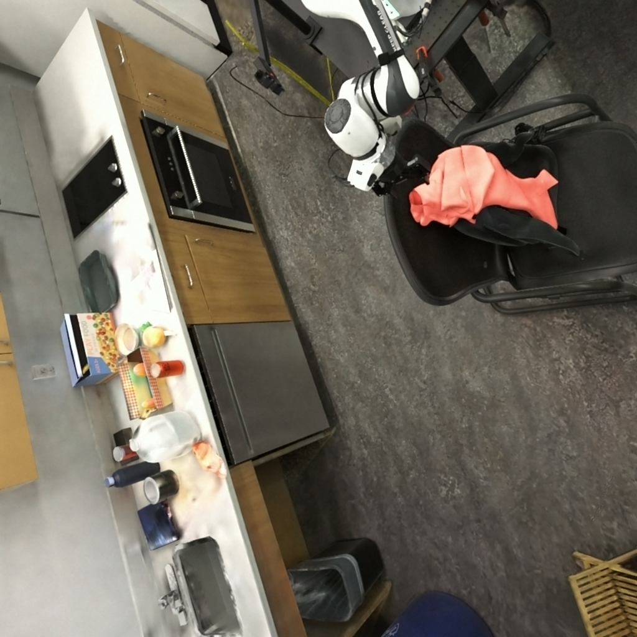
Can you tell how far the cupboard door at (170, 92) is from the camera? From where the picture was taken, the cupboard door at (170, 92) is about 8.4ft away.
Distance from camera: which is greater, the waste bin at (336, 595) or the red can at (176, 367)? From the camera's viewpoint, the farther of the waste bin at (336, 595) and the red can at (176, 367) is the waste bin.
the oven door at (205, 178) further from lens than the pink cloth at (483, 170) Yes
The dishwasher door at (289, 409) and the spot at pixel (603, 356): which is further from the camera? Of the dishwasher door at (289, 409) and the spot at pixel (603, 356), the more remote from the camera is the dishwasher door at (289, 409).
Is the camera more than 10ft away from the drawer at (192, 288)? No
How far from the camera would you say the spot at pixel (462, 235) is? By my estimate, the spot at pixel (462, 235) is 4.7ft from the camera.
